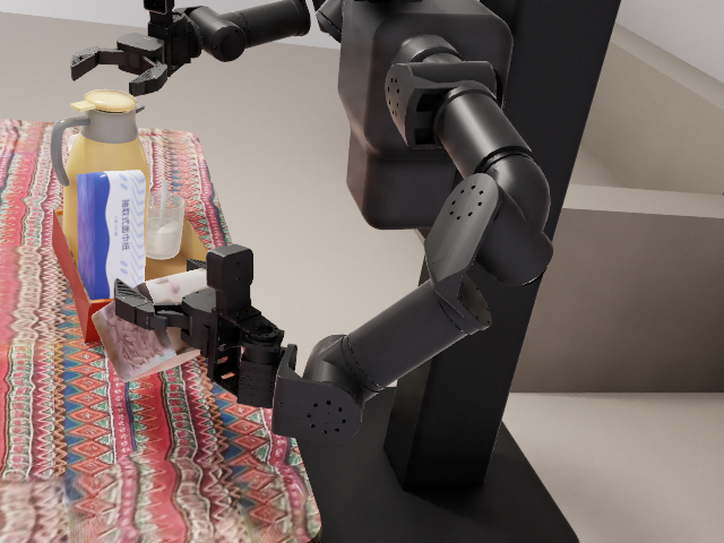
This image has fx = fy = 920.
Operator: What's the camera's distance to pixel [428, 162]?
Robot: about 4.7 ft
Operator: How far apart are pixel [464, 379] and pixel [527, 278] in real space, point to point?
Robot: about 2.4 ft
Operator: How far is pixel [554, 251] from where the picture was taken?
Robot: about 8.4 ft
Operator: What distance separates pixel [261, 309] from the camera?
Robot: about 9.8 ft
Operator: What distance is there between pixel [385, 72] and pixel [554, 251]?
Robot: about 4.5 ft
